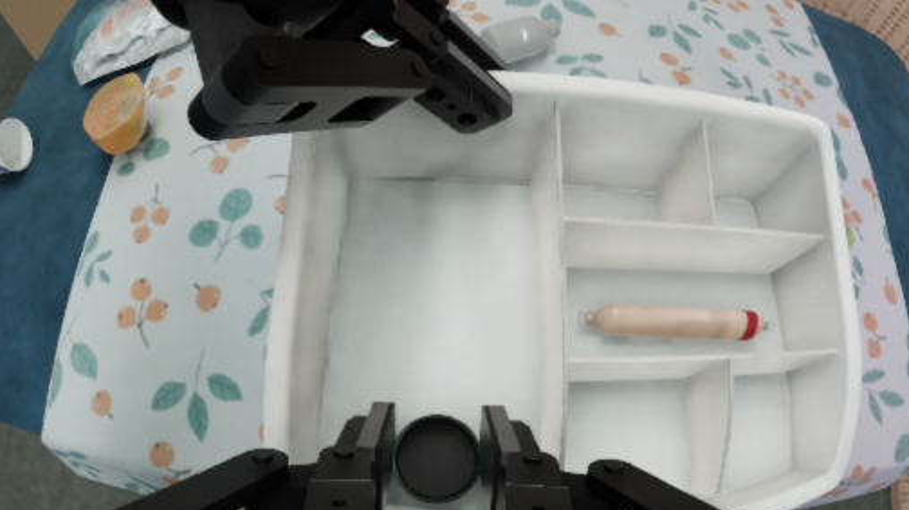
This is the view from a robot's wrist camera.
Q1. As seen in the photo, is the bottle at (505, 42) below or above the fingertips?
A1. Above

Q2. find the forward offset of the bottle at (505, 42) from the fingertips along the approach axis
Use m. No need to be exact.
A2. 0.34 m

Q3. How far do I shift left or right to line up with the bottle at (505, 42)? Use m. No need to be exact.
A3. Right by 0.07 m

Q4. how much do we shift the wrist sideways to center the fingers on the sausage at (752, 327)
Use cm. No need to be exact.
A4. Right by 13 cm

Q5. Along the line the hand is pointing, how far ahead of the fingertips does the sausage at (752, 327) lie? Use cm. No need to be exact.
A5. 3 cm

